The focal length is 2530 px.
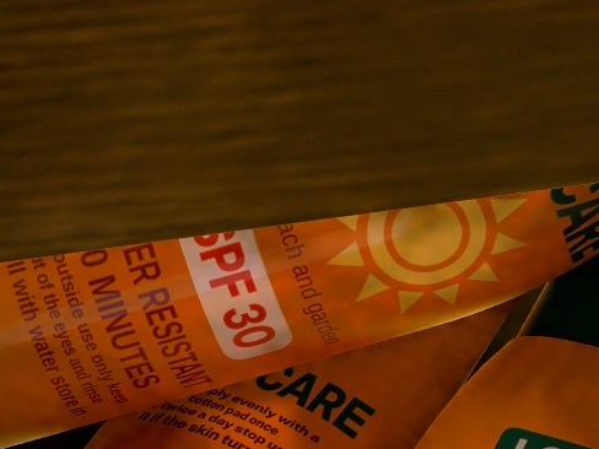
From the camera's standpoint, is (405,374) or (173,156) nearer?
(173,156)

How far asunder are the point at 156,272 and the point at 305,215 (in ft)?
0.477

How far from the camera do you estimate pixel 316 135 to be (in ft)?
0.841

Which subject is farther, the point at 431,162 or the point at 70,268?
the point at 70,268

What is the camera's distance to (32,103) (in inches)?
9.83

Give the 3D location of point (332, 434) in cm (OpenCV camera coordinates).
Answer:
(0.6, 3.7, 43.9)

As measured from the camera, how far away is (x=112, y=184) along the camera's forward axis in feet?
0.852

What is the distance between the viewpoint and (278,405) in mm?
441

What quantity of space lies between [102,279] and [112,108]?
6.30 inches

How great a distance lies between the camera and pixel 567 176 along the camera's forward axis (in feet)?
0.865

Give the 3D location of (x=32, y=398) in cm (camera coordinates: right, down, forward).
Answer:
(-4.4, 2.9, 42.0)

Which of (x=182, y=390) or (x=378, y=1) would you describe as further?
(x=182, y=390)

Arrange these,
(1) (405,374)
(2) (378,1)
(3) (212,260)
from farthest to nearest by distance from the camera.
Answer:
(1) (405,374) > (3) (212,260) > (2) (378,1)

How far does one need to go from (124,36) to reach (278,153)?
0.076 feet

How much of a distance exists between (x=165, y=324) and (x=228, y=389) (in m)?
0.035

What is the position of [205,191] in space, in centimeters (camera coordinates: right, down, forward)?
(-1.0, -0.3, 26.1)

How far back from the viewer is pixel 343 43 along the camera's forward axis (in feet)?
0.809

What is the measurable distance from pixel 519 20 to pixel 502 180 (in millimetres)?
23

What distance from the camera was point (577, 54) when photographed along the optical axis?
9.85 inches

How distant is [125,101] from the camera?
0.822 ft

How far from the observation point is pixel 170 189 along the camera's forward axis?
10.27 inches

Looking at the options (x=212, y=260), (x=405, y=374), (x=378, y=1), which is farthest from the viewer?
(x=405, y=374)
